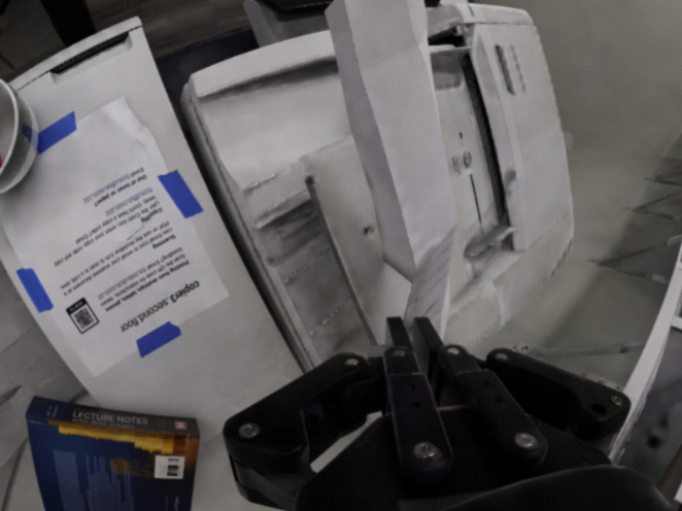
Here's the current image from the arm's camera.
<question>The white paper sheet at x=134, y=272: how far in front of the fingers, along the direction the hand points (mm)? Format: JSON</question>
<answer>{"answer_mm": 183}</answer>
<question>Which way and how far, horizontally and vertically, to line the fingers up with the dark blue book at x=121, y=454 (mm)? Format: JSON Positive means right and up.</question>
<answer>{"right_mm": -320, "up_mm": -235}</answer>
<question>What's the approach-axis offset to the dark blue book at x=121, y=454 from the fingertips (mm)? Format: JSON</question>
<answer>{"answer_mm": 106}</answer>
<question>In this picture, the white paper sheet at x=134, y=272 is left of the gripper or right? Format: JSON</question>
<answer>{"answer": "left"}</answer>
